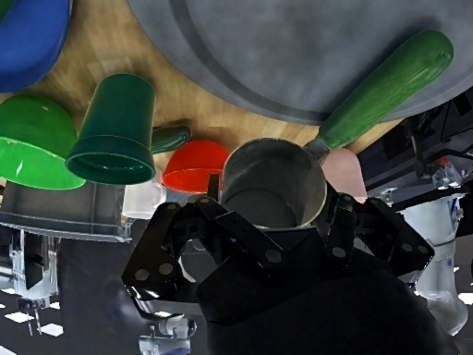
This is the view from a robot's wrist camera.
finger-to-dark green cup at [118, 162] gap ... 136 mm
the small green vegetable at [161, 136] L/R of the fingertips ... left
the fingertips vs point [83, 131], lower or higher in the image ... lower
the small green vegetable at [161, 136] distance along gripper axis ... 83 mm
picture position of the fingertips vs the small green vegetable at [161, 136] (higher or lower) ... lower
